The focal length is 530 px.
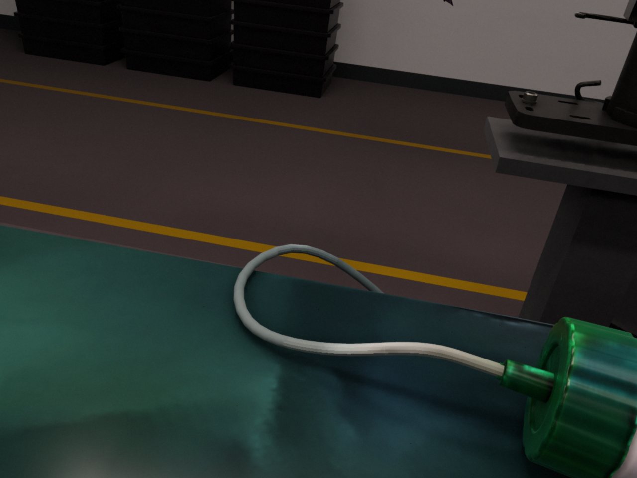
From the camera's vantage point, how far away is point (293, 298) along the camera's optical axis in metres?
0.24

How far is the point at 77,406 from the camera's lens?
0.18 metres

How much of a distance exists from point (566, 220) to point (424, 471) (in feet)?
1.12

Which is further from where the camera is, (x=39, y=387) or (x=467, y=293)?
(x=467, y=293)

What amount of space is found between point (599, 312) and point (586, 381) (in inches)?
13.67

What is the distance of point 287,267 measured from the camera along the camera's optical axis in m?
1.61

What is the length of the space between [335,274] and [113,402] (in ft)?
4.69

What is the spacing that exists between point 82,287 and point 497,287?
1.55m

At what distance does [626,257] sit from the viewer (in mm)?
425

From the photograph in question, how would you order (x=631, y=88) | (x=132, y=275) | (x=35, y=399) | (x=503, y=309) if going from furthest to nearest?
1. (x=503, y=309)
2. (x=631, y=88)
3. (x=132, y=275)
4. (x=35, y=399)

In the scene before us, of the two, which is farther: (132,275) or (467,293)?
(467,293)

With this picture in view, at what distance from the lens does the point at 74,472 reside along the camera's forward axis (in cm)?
15.6

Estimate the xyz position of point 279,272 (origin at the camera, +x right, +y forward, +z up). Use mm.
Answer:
(-115, 1584, -100)

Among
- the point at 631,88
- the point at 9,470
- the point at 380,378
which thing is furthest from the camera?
the point at 631,88

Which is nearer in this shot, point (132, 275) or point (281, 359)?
point (281, 359)

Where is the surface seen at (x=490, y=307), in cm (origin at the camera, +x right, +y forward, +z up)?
(49.5, 153.7, -19.7)

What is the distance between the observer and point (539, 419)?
0.17m

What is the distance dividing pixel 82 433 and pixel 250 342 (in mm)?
68

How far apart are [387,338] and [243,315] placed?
0.06 metres

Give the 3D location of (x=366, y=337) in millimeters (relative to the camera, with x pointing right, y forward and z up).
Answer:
(20, 221, -41)

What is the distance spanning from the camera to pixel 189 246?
166.1 cm

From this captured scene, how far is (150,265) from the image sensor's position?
9.87 inches

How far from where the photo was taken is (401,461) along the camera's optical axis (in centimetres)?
17.1
